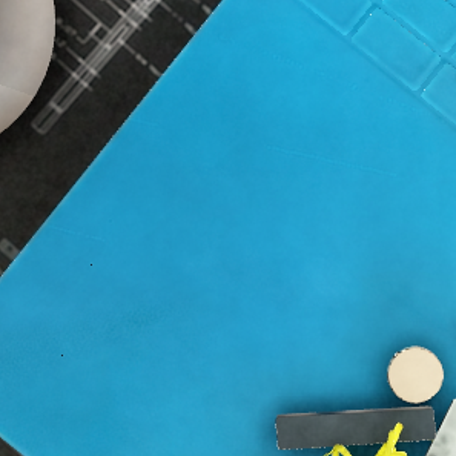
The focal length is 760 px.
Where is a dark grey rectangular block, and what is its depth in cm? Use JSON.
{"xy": [313, 436], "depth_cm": 23.7}
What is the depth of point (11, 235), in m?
0.246
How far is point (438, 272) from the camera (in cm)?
24.2
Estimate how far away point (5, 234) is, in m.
0.246
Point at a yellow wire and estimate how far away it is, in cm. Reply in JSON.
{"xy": [389, 447], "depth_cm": 23.2}
